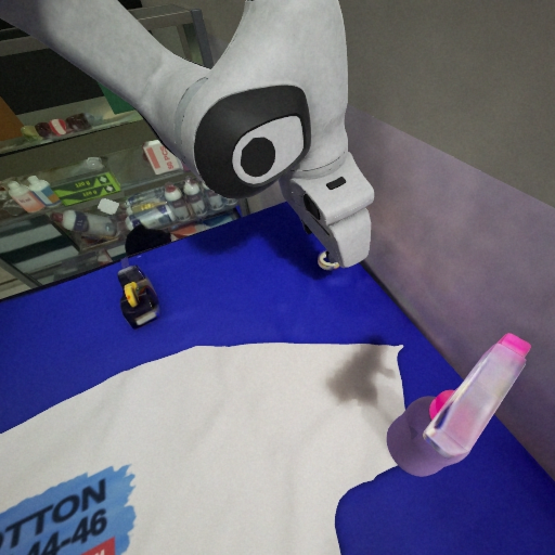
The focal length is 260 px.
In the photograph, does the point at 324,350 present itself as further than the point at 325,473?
Yes

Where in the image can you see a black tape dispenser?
(136, 298)

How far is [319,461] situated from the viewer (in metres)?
0.287

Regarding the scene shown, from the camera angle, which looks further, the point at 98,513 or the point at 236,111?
the point at 98,513

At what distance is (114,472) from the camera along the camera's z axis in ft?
0.982

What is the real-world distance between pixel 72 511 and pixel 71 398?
0.133 metres

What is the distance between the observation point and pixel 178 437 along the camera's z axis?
31.6 cm

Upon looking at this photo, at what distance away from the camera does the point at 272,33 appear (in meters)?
0.188

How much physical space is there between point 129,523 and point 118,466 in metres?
0.057

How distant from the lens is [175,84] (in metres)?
0.233

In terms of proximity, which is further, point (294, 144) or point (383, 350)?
point (383, 350)

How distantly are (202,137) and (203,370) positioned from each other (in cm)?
29.8

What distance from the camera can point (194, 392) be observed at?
1.142 feet

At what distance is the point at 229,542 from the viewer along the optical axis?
255 mm

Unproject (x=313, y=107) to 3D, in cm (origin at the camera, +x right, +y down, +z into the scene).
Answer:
(3.2, -15.1, 22.8)

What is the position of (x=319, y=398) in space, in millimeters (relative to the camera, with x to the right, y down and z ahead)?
(53, 154, 328)

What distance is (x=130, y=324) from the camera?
412 mm

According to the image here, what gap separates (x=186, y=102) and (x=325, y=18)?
0.400 ft
